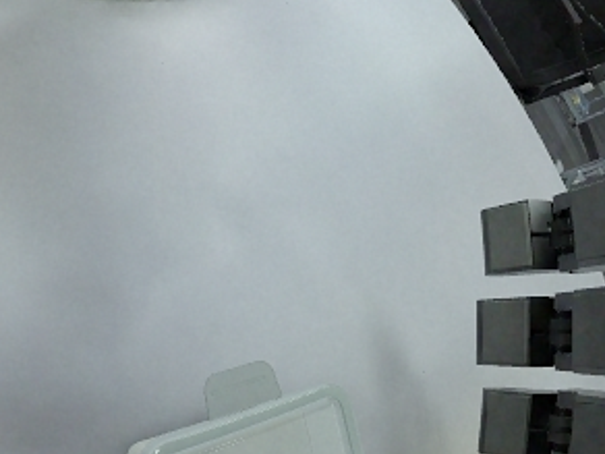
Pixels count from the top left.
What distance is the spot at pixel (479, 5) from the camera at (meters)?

Roughly 1.291 meters

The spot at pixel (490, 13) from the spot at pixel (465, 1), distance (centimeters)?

Roughly 8.3 centimeters

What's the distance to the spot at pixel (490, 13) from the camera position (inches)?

Roughly 51.1 inches

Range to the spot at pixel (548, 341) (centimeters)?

Roughly 17.6 centimeters

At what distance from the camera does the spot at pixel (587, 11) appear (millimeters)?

Roughly 1114 millimeters

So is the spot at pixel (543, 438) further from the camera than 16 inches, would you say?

No

